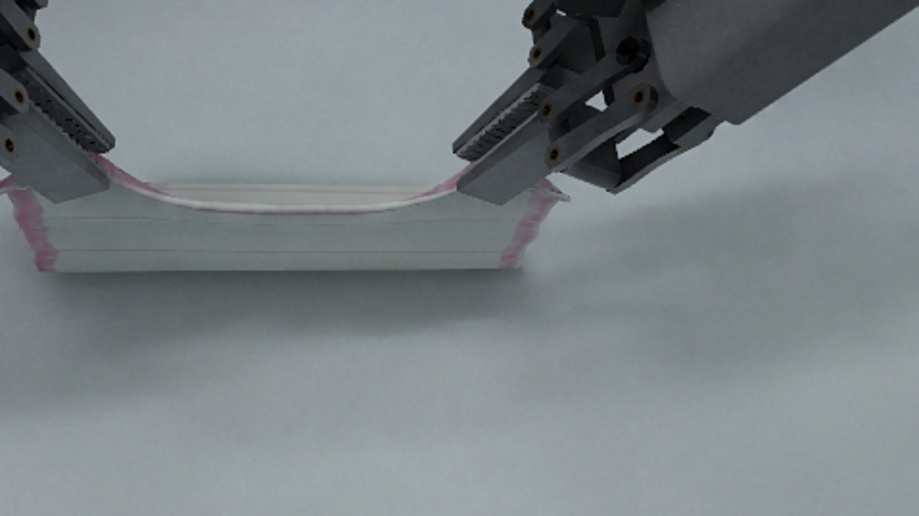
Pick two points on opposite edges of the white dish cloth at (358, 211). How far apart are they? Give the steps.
Physical span ≈ 22.4 cm
Edges: (13, 211), (550, 211)
Span in the image = 550 − 13 = 537 px
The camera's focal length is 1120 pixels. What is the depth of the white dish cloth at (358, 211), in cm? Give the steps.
Depth = focal length × physical span / span in the image = 1120 × 22.4 / 537 = 46.7 cm
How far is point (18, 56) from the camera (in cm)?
38.9
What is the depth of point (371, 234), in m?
0.52
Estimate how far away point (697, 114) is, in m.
0.38
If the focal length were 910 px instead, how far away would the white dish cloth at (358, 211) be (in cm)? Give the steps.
Depth = focal length × physical span / span in the image = 910 × 22.4 / 537 = 38.0 cm
